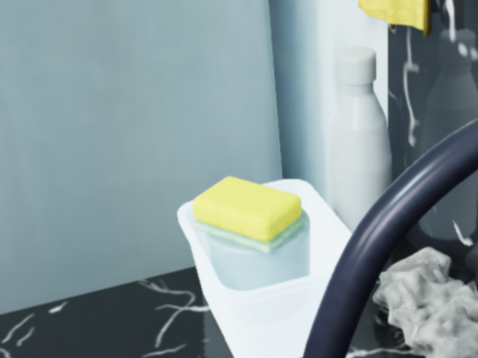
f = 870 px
Operator: What's the physical length of the yellow sponge (millimeters)?
Robot: Approximately 81 mm
Operator: Judging from the image, how far is the grey rag at x=423, y=288 from the yellow sponge at x=269, y=214 (millimeters)?
Robot: Approximately 127 mm
